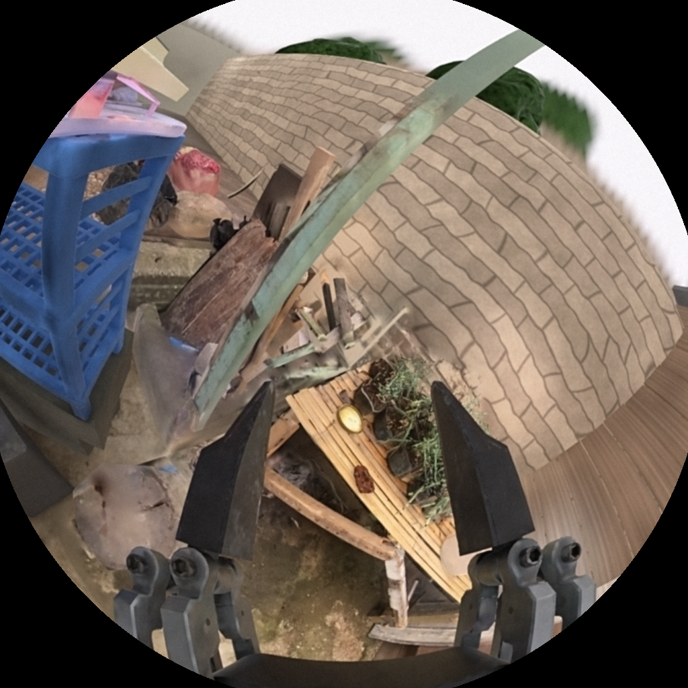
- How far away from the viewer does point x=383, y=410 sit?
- 24 inches
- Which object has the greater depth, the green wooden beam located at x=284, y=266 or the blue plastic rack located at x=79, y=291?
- The green wooden beam
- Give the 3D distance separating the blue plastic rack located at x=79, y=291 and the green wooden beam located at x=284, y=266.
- 10 inches
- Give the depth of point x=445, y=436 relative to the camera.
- 3 inches
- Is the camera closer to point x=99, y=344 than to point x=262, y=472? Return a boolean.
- False
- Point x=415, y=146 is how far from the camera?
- 9 inches
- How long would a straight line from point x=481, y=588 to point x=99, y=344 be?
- 17 inches
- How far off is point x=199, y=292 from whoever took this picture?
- 23 inches
